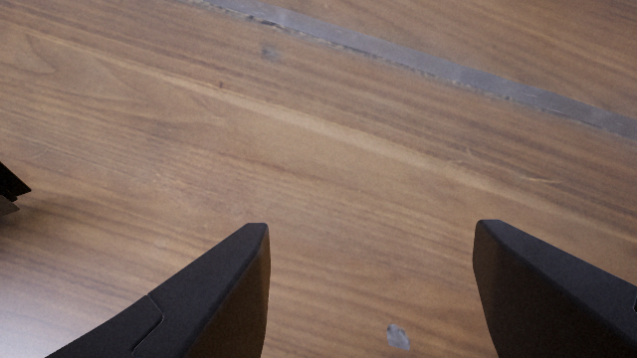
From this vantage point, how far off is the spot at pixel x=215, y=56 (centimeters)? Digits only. 42.9
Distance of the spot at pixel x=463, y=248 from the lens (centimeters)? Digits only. 39.4
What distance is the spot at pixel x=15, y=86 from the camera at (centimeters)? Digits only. 40.3
